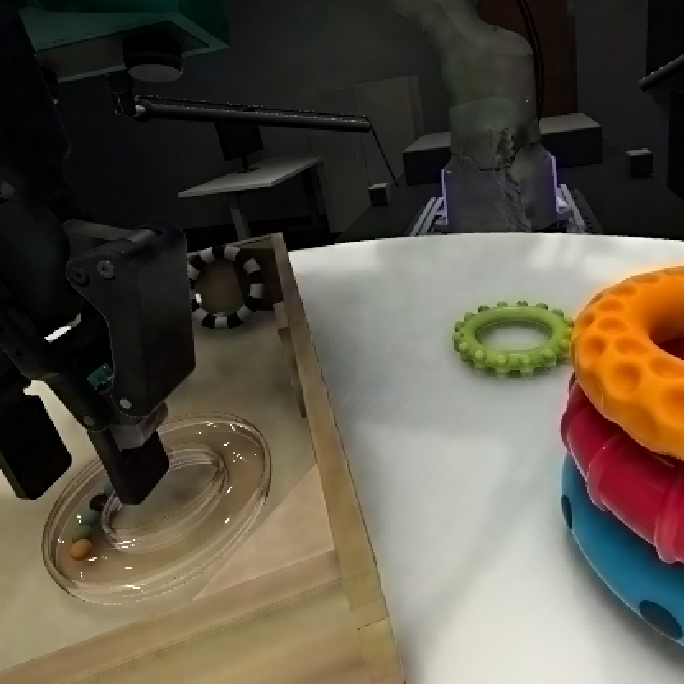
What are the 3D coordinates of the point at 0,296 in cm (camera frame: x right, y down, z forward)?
(-10.2, -1.5, 16.1)

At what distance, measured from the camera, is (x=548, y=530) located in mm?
176

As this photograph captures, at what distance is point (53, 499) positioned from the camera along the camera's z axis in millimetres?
249

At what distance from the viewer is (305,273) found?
446 mm

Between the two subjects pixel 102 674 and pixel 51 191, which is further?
pixel 51 191

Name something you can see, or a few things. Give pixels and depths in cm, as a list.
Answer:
- clear ring [104,566]: 18.0 cm
- light green ring [502,362]: 24.7 cm

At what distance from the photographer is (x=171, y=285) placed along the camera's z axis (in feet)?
0.533

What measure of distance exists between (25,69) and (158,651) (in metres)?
0.157

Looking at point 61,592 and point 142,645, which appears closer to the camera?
point 142,645

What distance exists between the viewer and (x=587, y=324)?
14.3 centimetres

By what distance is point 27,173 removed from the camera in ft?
0.484

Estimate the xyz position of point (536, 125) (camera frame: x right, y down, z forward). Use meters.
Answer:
(0.244, -0.269, 0.564)

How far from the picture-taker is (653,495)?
119mm

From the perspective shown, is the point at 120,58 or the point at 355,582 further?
the point at 120,58

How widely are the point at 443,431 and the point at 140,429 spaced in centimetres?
12.4

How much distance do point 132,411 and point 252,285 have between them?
19.5cm

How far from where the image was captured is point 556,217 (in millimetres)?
607

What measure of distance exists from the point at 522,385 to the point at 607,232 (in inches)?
22.09
